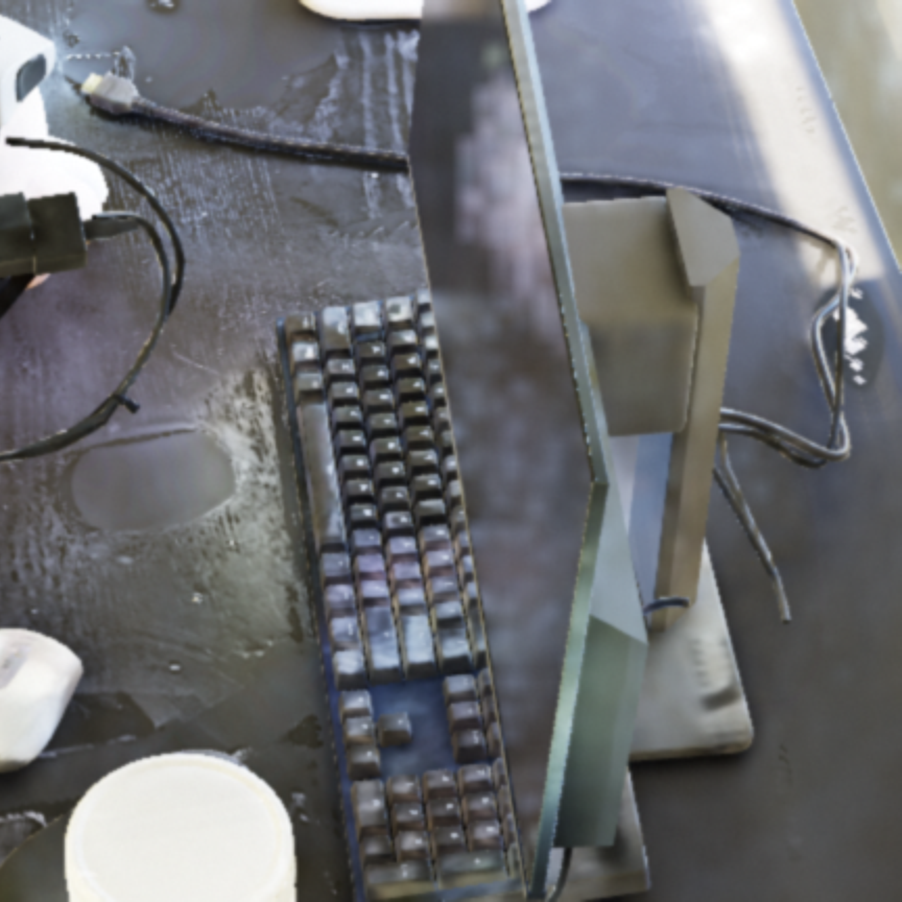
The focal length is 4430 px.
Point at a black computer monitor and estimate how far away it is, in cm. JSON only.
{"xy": [579, 439], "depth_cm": 202.2}
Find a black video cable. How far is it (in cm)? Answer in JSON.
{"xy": [117, 90], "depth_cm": 276.2}
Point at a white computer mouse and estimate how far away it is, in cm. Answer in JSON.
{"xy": [15, 681], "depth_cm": 240.2}
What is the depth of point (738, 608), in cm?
245.9
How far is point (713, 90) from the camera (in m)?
2.752
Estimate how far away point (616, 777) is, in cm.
218.5
